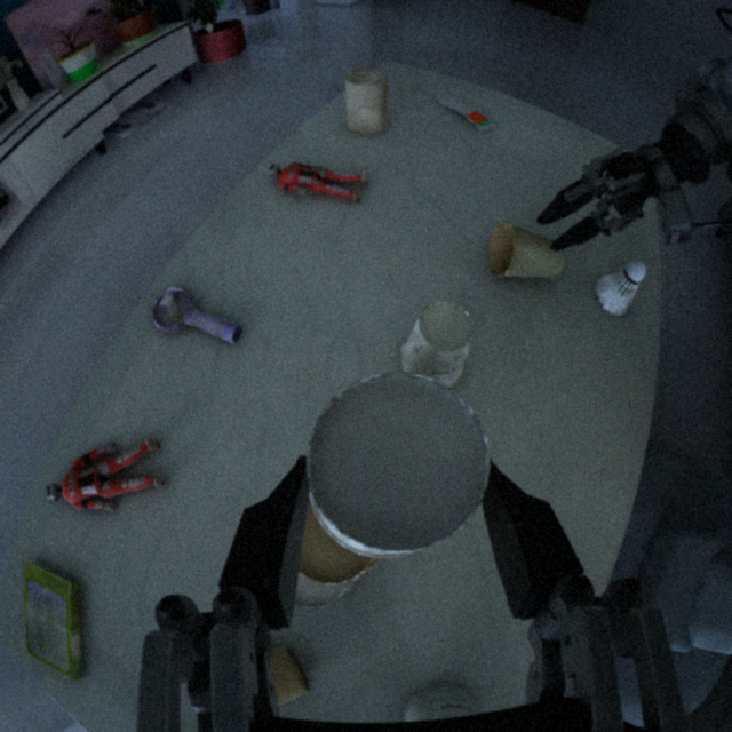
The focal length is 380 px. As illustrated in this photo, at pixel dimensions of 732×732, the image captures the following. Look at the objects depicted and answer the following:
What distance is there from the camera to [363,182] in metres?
0.518

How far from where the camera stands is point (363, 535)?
0.320ft

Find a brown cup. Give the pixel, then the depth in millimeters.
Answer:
(504, 243), 464 millimeters

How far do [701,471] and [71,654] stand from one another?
1067 millimetres

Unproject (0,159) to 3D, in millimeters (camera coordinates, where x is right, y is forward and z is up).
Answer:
(-1453, 814, 821)

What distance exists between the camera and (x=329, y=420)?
0.110 m

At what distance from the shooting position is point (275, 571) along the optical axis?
2.87 inches

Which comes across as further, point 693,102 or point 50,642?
point 50,642

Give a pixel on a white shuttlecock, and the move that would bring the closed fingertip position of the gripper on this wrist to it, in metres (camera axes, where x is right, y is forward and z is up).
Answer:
[635, 276], offset (0.338, 0.259, 0.150)

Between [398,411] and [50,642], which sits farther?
[50,642]

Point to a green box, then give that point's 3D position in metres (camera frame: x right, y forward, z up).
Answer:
(52, 590), at (-0.378, 0.280, -0.270)

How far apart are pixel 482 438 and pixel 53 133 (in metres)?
1.895

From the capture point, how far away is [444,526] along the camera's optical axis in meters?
0.098

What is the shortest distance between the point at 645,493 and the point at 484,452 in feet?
2.110

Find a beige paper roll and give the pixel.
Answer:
(371, 109)

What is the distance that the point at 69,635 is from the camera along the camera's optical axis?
0.261 metres

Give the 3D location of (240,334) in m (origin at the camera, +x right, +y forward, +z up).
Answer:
(-0.148, 0.426, 0.037)

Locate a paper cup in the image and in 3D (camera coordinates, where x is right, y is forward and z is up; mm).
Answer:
(418, 443), at (15, 108, -23)

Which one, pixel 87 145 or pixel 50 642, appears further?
pixel 87 145

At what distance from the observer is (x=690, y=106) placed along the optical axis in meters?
0.203

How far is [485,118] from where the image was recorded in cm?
60.6

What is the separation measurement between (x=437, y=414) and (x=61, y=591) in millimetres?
488
